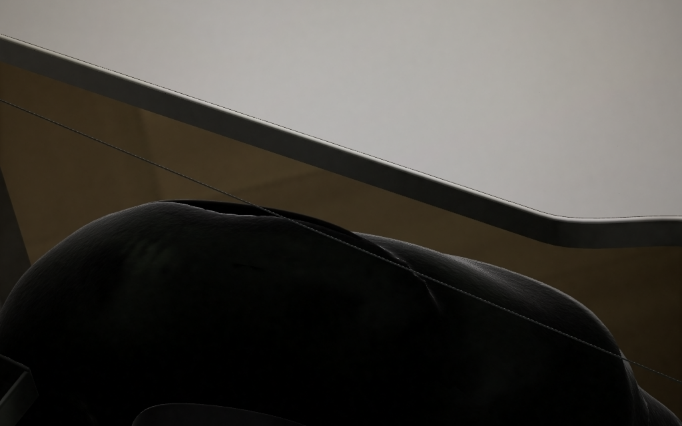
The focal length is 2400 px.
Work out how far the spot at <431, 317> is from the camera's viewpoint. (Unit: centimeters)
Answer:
Close to 94.5cm.
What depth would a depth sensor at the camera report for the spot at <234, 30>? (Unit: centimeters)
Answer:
Somewhere near 134.1cm.
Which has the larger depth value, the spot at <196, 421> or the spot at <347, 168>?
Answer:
The spot at <347, 168> is the farther one.
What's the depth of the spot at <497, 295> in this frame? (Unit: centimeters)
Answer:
Close to 98.0cm.
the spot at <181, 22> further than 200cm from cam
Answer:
no
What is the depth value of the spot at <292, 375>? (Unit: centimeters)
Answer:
94.3cm, roughly.
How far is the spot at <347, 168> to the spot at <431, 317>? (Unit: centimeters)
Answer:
The distance is about 34.9cm.
